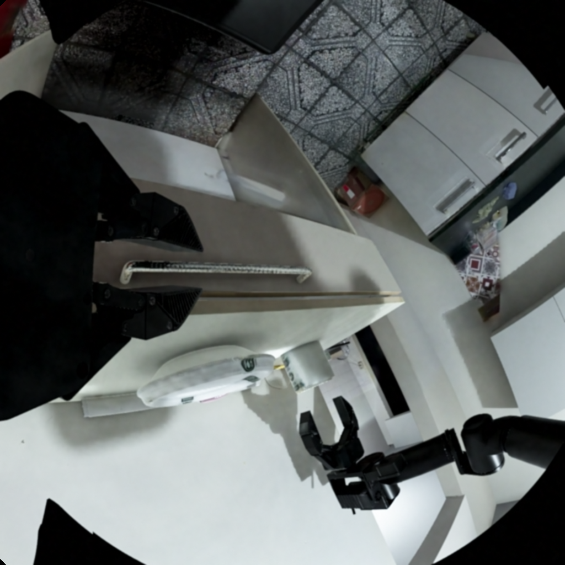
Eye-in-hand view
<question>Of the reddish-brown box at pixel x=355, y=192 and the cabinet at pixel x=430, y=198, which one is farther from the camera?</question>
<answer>Farther: the reddish-brown box</answer>
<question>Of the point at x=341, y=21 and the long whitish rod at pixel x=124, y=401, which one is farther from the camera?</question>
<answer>Farther: the point at x=341, y=21</answer>
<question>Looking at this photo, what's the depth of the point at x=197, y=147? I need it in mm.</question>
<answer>Roughly 1099mm.</answer>
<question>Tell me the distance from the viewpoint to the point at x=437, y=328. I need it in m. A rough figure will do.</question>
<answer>1.58m or so.</answer>
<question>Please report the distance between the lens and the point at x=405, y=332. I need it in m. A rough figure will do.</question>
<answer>Somewhere near 1.42m.</answer>
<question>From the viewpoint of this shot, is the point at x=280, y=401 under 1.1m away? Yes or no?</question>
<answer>Yes.</answer>
